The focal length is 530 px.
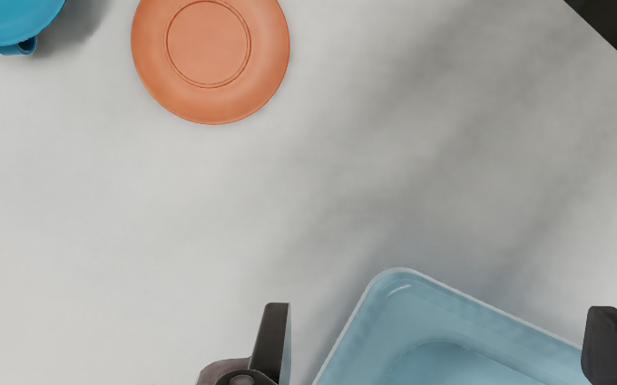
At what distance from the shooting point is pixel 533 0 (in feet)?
1.035

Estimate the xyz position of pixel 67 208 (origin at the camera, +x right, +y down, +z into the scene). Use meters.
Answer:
(-0.158, 0.011, 0.352)

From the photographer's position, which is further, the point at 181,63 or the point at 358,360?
the point at 181,63

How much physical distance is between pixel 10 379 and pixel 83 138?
0.593 feet

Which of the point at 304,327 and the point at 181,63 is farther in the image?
the point at 304,327

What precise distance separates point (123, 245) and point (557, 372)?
268mm

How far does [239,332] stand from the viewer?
0.362 meters

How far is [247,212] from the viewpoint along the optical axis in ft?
1.138

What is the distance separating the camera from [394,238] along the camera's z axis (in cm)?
34.5

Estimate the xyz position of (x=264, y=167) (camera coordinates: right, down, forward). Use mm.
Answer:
(-28, -16, 341)

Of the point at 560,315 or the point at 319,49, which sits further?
the point at 560,315

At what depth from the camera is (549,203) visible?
13.24 inches

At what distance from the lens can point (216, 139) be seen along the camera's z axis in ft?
1.114

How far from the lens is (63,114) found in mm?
341

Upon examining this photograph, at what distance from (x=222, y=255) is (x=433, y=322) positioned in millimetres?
156

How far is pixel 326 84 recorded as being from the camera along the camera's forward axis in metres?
0.330

